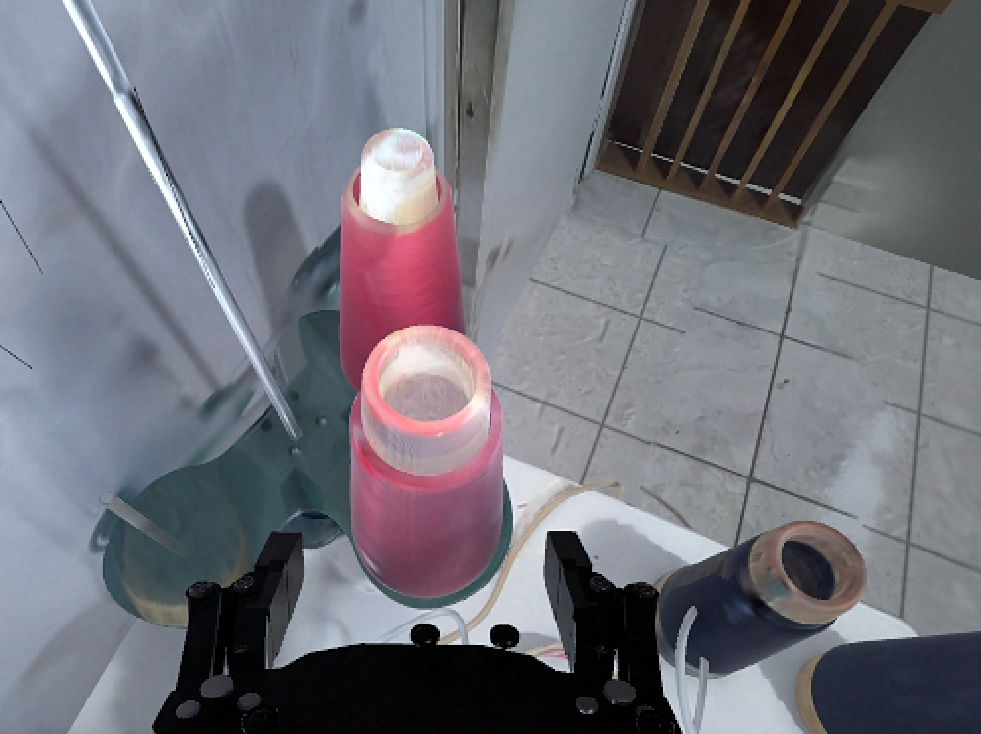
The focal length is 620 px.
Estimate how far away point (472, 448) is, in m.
0.209
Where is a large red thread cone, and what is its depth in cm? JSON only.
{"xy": [429, 395], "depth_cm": 24.4}
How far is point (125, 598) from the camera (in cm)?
33.5
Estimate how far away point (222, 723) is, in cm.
10.5
